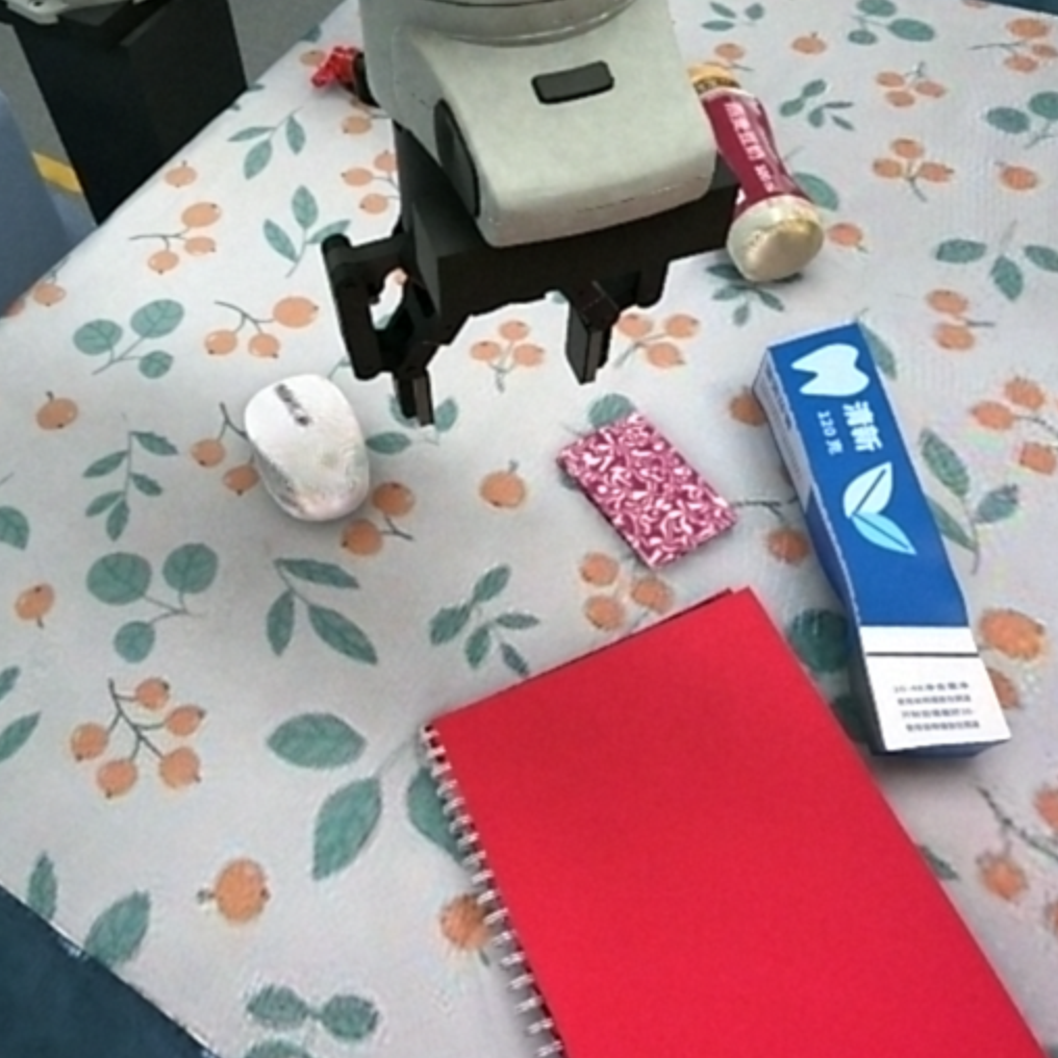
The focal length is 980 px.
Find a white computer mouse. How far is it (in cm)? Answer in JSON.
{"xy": [311, 469], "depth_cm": 53.1}
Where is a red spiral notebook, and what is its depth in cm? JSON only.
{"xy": [734, 911], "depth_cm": 39.8}
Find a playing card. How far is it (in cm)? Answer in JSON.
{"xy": [644, 477], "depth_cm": 53.6}
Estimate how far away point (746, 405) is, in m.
0.57
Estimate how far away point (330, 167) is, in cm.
72.2
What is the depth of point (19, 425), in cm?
59.5
